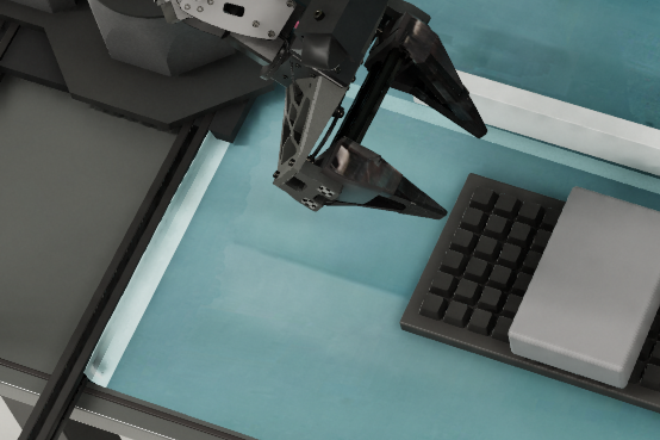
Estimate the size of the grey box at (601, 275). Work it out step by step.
Physical size ~ 13.3 cm
Edge pixels: (562, 369), (632, 202)
Size in the image = sqrt((632 - 562)**2 + (369 - 202)**2) = 181 px
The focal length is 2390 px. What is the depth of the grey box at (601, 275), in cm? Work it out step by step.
Distance = focal length * physical size / size in the image = 2390 * 13.3 / 181 = 175.6 cm
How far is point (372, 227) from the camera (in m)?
1.786
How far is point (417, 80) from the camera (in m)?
1.654
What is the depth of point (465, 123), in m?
1.656
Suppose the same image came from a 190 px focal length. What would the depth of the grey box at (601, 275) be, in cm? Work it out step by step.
Distance = focal length * physical size / size in the image = 190 * 13.3 / 181 = 14.0 cm
